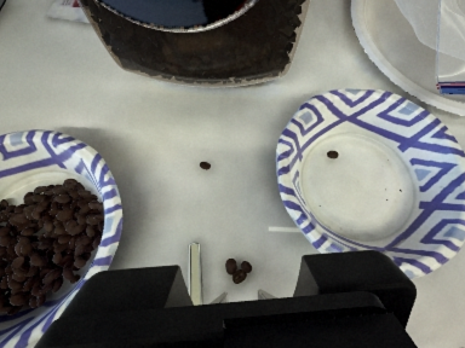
> Before grasping the nearly empty bowl located at (x=431, y=201), what lateral and vertical alignment move is needed? Answer in a sentence.
To point right at the nearly empty bowl located at (x=431, y=201), I need to shift 15.5 centimetres right and 4.2 centimetres up.
> Left or right: where is the spot at pixel (x=105, y=225) relative to the jaws? Answer in a sentence.
In the photo, the spot at pixel (x=105, y=225) is found to the left of the gripper.
> What's the depth of the nearly empty bowl located at (x=431, y=201) in this frame? Answer in a sentence.
The camera's distance to the nearly empty bowl located at (x=431, y=201) comes out to 18.3 centimetres.
